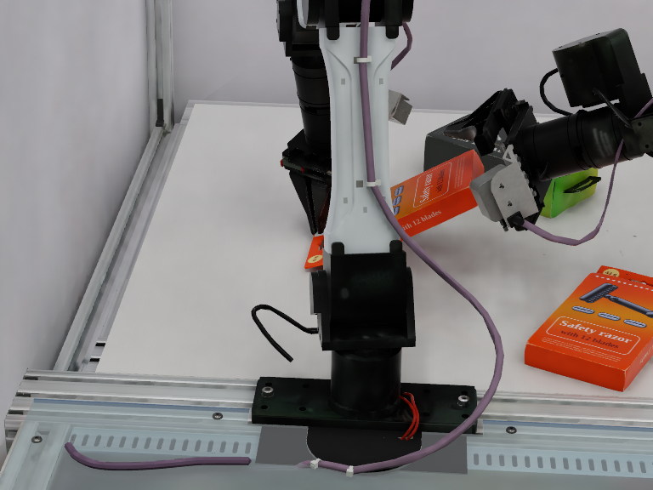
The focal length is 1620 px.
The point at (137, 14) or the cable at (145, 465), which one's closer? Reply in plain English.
Of the cable at (145, 465) and the point at (137, 14), the shallower in depth is the cable at (145, 465).

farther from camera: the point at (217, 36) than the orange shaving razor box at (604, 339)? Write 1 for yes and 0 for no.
1

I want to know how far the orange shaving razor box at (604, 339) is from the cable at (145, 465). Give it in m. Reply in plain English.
The cable at (145, 465) lies at a distance from the orange shaving razor box at (604, 339) of about 0.46 m.

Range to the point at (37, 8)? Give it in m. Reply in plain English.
The point at (37, 8) appears at a camera distance of 1.49 m.

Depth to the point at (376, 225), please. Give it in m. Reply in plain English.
The range from the camera to the point at (376, 225) is 1.40 m.

